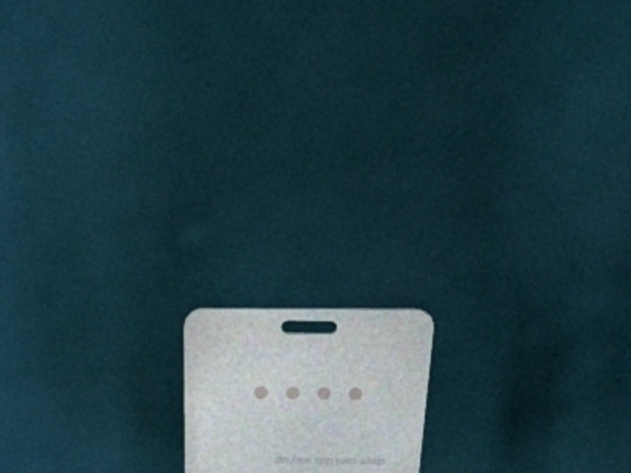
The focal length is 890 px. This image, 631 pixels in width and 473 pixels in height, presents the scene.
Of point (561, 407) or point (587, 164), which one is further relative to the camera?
point (561, 407)

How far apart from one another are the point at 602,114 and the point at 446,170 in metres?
0.034

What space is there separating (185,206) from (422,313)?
5.8cm

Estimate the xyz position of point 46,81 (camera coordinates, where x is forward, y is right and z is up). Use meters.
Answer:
(0.177, -0.055, 0.032)

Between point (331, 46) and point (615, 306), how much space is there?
0.292ft

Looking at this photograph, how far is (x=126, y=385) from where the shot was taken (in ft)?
0.673

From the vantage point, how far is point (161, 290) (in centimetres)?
19.7

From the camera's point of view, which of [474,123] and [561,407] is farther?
[561,407]

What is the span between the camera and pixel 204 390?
20.5 cm

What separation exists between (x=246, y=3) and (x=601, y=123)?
0.257ft

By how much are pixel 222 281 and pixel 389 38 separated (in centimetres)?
6.4

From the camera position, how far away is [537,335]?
0.683 feet

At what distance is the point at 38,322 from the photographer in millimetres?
197

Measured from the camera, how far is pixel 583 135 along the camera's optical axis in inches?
7.50

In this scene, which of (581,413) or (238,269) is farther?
(581,413)

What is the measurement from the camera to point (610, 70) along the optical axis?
186mm

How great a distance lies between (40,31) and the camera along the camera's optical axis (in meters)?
0.173

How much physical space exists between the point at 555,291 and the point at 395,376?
1.62 inches

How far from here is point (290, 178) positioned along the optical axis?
0.620ft

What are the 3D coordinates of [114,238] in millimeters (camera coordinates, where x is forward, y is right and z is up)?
(191, -44, -1)

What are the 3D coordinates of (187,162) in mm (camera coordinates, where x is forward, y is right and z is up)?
(186, -27, 16)
